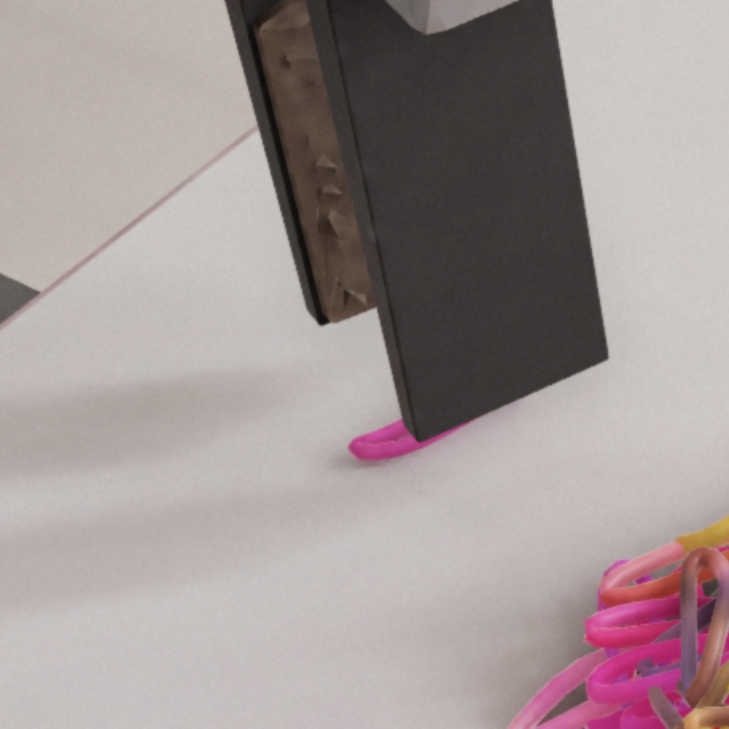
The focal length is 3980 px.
Q1. how far away is pixel (456, 38) from the camera in this shot
Reply in plain English.
A1. From the viewpoint of this photo, pixel (456, 38) is 0.442 meters away.

Q2. How far is pixel (320, 288) from where the picture was taken? Reply in plain English.
A2. From where the picture was taken, pixel (320, 288) is about 0.490 meters away.

Q3. Give me the range from the camera to pixel (642, 599). Reply in plain English.
A3. The image puts pixel (642, 599) at a depth of 0.451 meters.

Q4. Where along the depth axis is pixel (441, 156), counting from the camera? Reply in plain English.
A4. The camera sees pixel (441, 156) at a depth of 0.450 meters.

Q5. What's the distance between pixel (441, 156) and pixel (430, 330)? Reply in plain English.
A5. The distance of pixel (441, 156) from pixel (430, 330) is about 0.024 meters.

Q6. Work out how far pixel (430, 330) is from the camera's viewpoint. Reply in plain English.
A6. The camera sees pixel (430, 330) at a depth of 0.464 meters.

Q7. How far back from the lens is pixel (543, 67)? Reply in plain English.
A7. Pixel (543, 67) appears at a camera distance of 0.450 meters.

